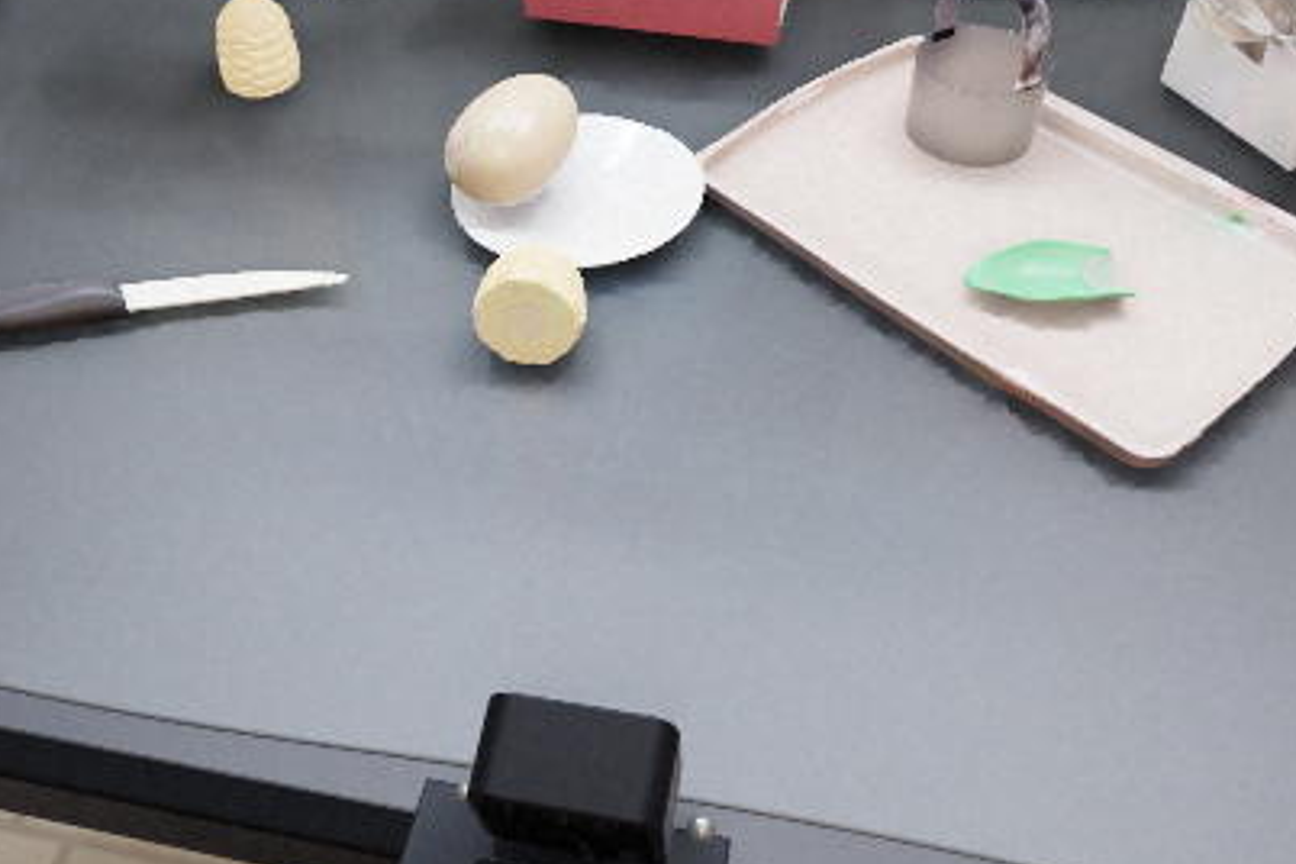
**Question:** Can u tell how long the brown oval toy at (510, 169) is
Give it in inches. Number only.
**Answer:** 2.3

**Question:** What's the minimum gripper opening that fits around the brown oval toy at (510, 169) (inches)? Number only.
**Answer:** 1.6

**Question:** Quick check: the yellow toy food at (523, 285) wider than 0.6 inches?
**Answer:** Yes.

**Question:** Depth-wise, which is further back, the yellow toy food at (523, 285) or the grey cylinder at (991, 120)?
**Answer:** grey cylinder

